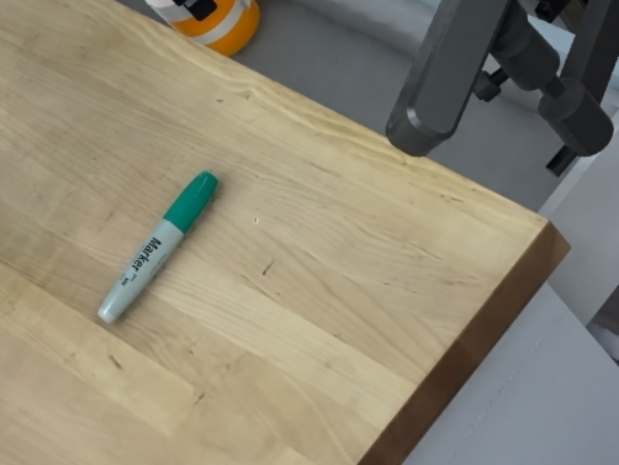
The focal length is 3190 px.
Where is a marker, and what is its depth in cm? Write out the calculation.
Pixel: (115, 300)
Endpoints: (103, 319), (173, 225)
Apparent size = √((173 − 103)² + (319 − 225)²) = 117 px
True size ≈ 8.9 cm
Depth = focal length × true size / apparent size = 3190 × 8.9 / 117 = 242.7 cm
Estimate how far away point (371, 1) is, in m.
2.573
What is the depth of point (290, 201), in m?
2.381
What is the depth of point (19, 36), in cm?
267.2
